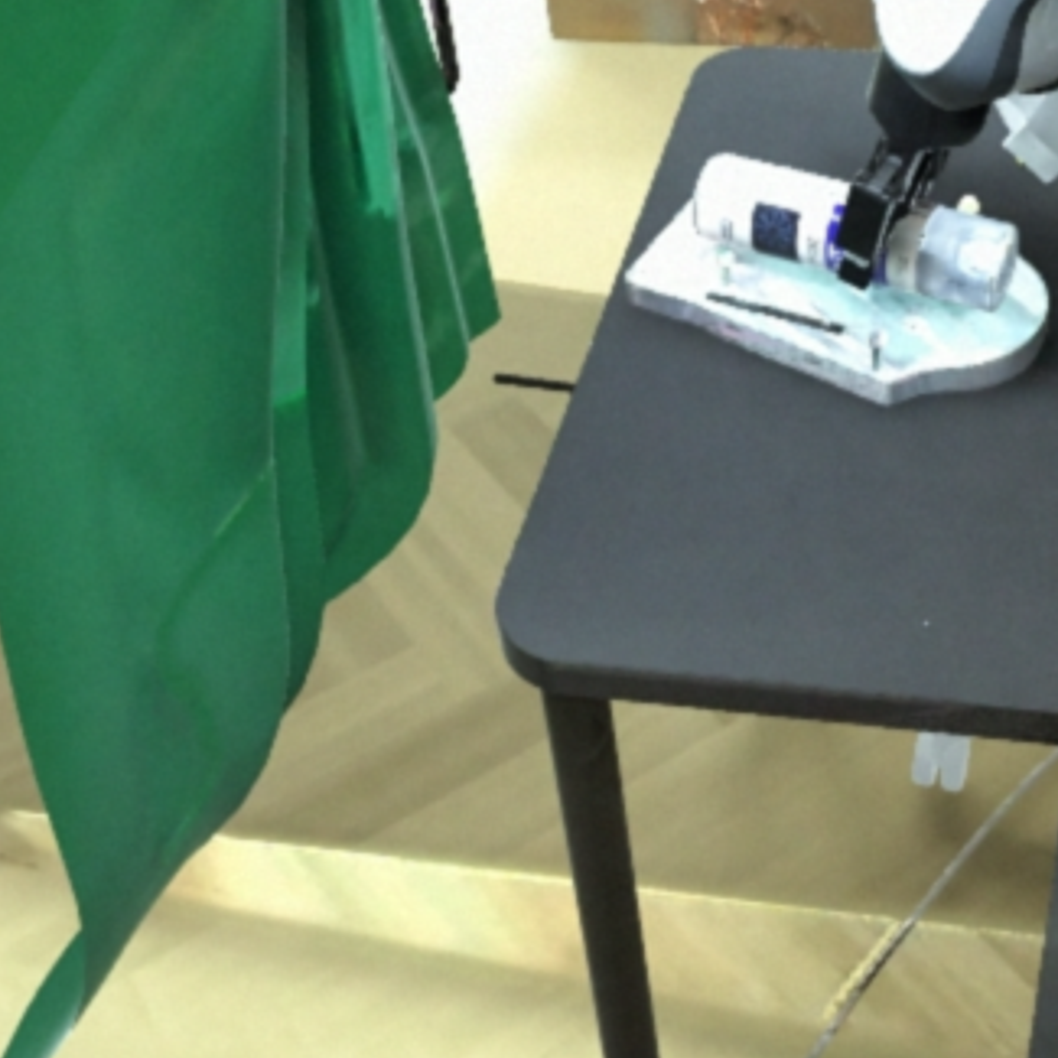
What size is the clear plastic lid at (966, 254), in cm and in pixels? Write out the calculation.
Actual span: about 5.8 cm
Endpoints: (955, 302), (976, 214)
Span in pixels = sqrt((976 - 955)^2 + (302 - 214)^2) = 90 px
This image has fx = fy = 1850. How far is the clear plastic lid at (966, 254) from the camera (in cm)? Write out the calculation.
Distance = focal length * actual span / span in pixels = 1850 * 5.8 / 90 = 119.2 cm
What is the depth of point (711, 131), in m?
1.440
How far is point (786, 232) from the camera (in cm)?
121.3
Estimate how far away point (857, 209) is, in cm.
112.7
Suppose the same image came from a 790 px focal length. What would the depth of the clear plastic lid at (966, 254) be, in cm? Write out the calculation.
Distance = focal length * actual span / span in pixels = 790 * 5.8 / 90 = 50.9 cm
